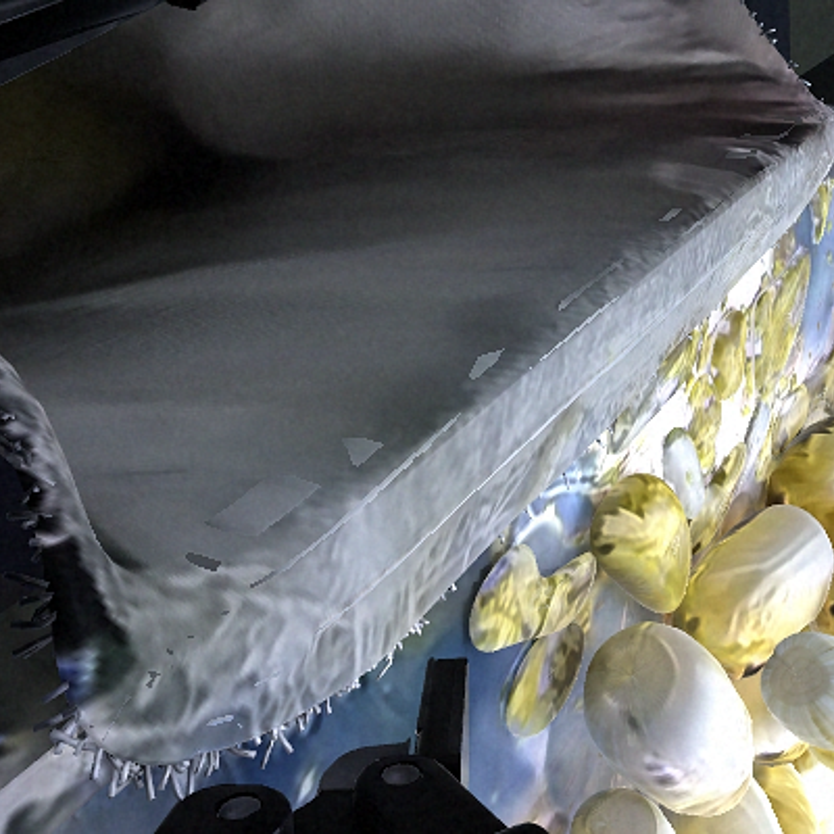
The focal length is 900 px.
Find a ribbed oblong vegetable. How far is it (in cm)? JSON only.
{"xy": [812, 678], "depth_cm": 47.7}
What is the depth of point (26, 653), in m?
0.20
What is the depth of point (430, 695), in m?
0.14
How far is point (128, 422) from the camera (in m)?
0.31
